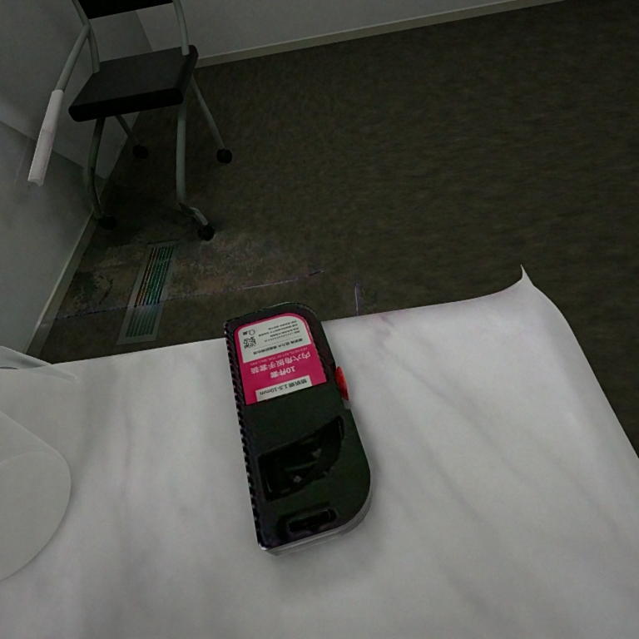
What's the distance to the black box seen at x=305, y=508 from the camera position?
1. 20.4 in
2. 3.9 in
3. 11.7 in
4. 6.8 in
3
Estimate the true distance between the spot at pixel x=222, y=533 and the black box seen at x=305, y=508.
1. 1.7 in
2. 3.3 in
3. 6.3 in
2
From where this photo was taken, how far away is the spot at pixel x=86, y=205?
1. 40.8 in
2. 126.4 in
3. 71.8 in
3
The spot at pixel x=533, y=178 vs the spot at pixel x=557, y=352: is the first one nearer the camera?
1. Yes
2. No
2
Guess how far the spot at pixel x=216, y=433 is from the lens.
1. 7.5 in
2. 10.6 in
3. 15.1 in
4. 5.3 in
3
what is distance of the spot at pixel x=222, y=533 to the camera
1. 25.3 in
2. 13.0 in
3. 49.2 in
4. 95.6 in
2
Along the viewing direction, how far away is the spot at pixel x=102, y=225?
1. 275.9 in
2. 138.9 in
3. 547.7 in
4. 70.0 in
4
